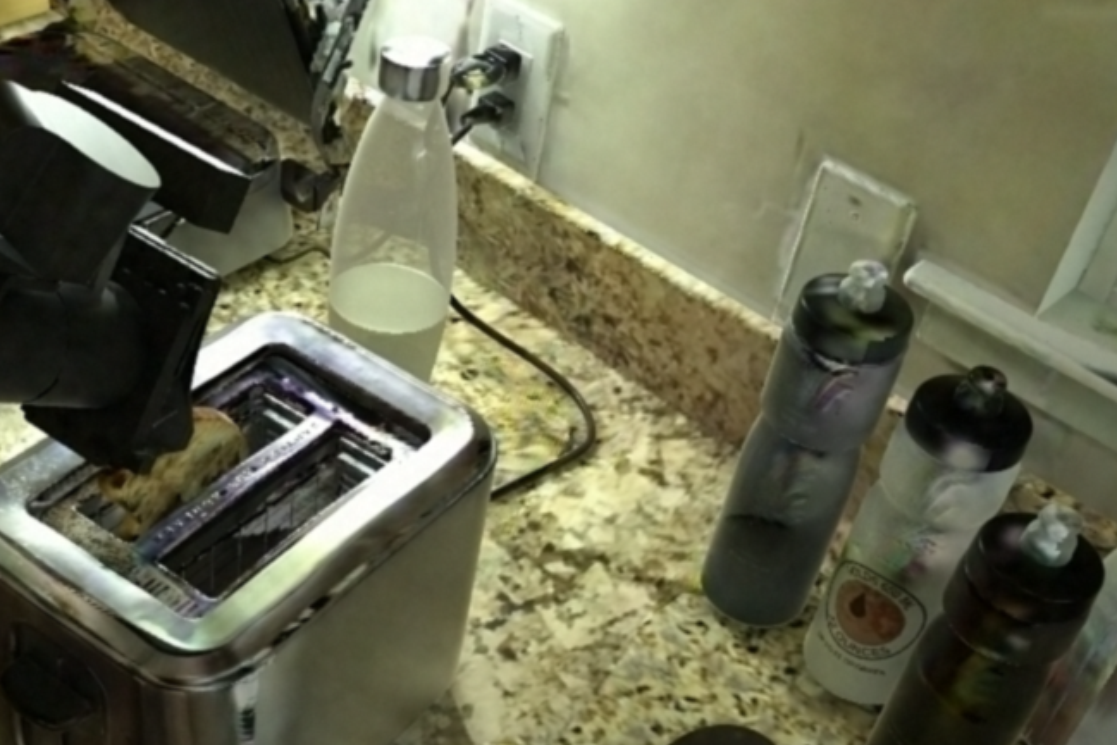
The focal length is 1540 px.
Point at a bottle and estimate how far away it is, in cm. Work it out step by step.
Pixel: (394, 186)
Edges: (334, 228), (455, 243)
Size in the image = √((455 − 334)² + (243 − 228)²) = 122 px
Real size ≈ 8.3 cm
Distance = focal length × real size / size in the image = 1540 × 8.3 / 122 = 104.8 cm
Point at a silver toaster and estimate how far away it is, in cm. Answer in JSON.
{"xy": [104, 677], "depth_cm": 72.2}
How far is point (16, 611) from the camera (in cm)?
74.4
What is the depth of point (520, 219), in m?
1.208
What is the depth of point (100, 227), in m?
0.578
